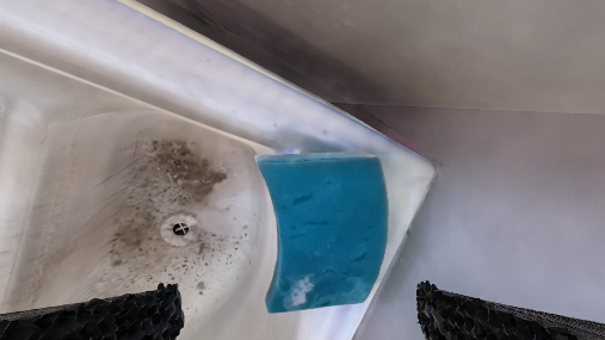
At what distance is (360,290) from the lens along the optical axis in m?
0.17

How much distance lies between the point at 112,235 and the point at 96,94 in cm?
25.3

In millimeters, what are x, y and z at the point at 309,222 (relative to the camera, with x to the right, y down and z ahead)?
(6, 33, 145)

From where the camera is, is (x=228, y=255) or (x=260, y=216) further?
(x=228, y=255)

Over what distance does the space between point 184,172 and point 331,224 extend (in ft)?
1.02

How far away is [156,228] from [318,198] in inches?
14.47

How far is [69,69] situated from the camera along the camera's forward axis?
12.7 cm

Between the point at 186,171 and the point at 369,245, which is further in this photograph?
the point at 186,171

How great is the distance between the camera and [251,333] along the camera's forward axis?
12.87 inches

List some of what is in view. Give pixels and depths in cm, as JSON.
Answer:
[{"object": "blue sponge", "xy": [347, 197], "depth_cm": 14.3}]

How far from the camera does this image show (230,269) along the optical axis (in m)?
0.44

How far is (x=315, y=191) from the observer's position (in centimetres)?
14.0

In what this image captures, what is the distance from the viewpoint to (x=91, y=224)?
0.31 metres

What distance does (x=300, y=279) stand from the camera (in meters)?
0.16

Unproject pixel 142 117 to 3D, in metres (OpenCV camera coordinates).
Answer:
(-0.182, -0.061, 0.296)

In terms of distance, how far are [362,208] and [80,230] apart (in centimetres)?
32.6

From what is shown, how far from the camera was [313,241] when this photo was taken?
0.488 ft
